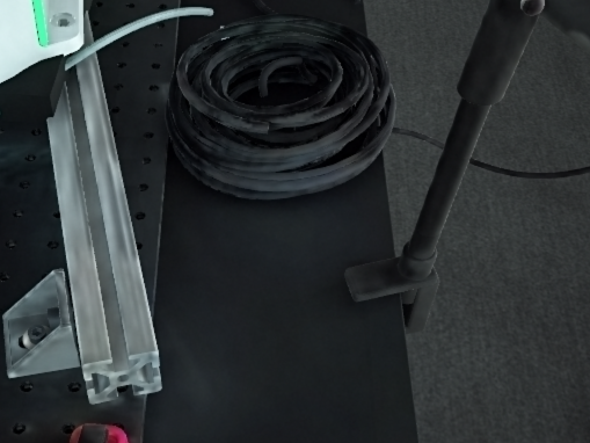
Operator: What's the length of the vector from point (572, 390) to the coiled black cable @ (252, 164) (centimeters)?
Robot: 108.3 cm
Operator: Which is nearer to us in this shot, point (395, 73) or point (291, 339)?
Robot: point (291, 339)
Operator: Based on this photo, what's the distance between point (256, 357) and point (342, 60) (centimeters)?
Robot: 25.0 cm
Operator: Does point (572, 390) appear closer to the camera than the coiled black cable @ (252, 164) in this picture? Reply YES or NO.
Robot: NO
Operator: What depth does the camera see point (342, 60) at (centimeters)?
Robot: 66.2 cm
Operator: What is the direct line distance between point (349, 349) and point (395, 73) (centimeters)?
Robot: 158.8 cm
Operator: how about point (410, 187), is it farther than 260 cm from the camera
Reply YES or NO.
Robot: NO
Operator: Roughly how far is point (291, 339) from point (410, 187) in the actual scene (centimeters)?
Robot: 130.2 cm
